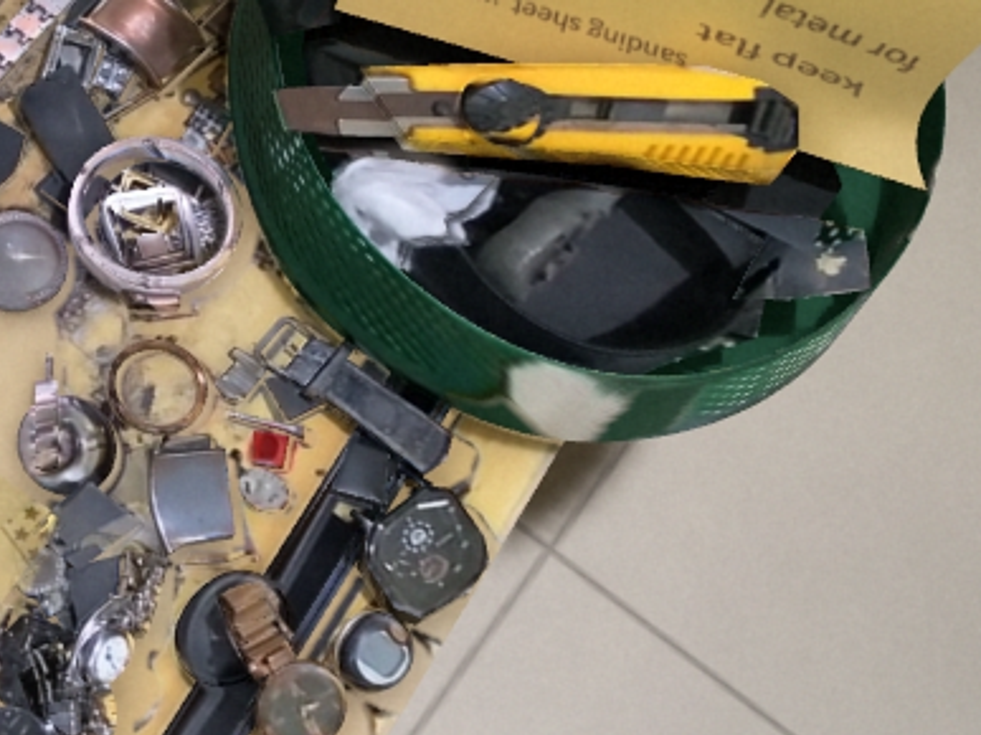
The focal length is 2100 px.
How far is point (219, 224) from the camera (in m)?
0.793
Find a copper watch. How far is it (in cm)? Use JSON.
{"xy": [302, 685], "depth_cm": 73.8}
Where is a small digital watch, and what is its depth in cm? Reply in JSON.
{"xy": [366, 655], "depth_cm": 74.8}
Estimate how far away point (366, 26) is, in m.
0.784
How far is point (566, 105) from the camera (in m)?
0.748
